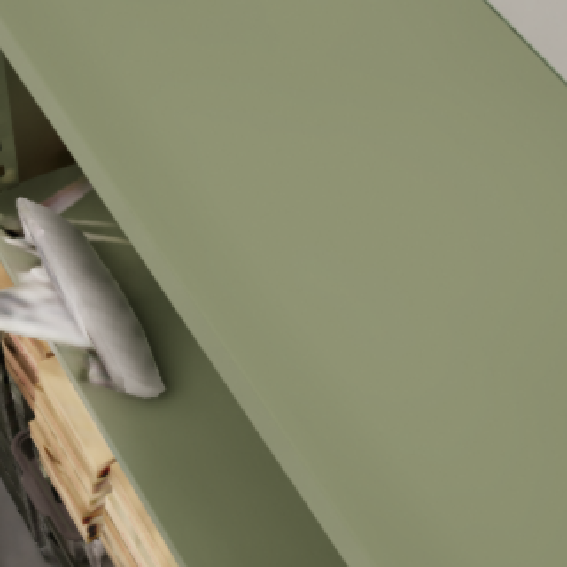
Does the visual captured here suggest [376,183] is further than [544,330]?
Yes

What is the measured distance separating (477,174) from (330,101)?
0.113 m

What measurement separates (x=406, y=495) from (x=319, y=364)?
0.086 meters

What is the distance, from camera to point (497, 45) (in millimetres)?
641

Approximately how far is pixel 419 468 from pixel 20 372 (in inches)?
33.35

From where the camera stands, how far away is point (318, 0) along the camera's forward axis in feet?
2.044

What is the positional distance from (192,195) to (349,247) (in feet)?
0.335

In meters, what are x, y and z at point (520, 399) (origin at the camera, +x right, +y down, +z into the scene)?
(0.138, 0.068, 0.466)

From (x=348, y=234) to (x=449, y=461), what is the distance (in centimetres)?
15.5

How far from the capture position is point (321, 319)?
467mm

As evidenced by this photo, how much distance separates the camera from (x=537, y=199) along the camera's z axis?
559 mm

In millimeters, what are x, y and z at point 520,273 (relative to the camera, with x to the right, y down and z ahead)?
(152, -6, 518)

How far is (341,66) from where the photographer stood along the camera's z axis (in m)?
0.589

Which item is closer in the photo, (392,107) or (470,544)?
(470,544)

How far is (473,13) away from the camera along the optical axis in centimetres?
65.7

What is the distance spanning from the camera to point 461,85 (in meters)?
0.606

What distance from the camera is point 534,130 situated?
596 millimetres

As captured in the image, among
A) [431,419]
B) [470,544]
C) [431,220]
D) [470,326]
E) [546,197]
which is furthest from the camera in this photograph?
[546,197]

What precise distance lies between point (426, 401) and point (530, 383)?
0.070 meters

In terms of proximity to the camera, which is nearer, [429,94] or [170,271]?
[170,271]

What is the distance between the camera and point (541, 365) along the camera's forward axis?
1.582ft

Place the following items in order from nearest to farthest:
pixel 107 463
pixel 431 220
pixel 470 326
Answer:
pixel 470 326 < pixel 431 220 < pixel 107 463

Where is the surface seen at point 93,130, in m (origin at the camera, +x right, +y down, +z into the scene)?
(-0.119, -0.095, 0.507)
